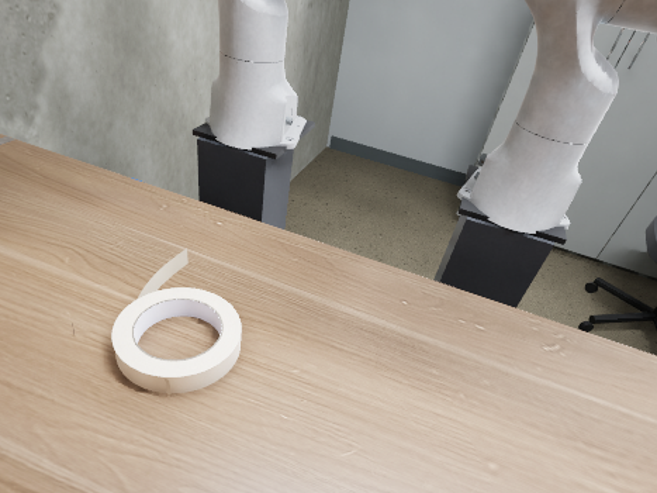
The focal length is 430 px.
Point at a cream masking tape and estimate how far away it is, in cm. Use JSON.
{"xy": [183, 373], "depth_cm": 37.1}
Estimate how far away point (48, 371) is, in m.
0.382
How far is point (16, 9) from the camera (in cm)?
85.5
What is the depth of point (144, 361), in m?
0.375
